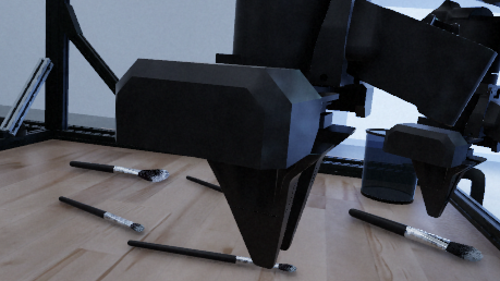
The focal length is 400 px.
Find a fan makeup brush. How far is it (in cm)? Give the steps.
Position in the image: (146, 175)
Edge pixels: (81, 168), (168, 176)
Apparent span = sqrt((168 - 81)**2 + (176 - 168)**2) = 87 px
True span ~ 13.3 cm
Depth = focal length * true span / apparent span = 400 * 13.3 / 87 = 61.1 cm
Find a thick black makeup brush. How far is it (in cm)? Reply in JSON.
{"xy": [405, 230], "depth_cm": 45.1}
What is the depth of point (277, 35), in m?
0.170
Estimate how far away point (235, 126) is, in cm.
11.2
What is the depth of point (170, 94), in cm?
11.9
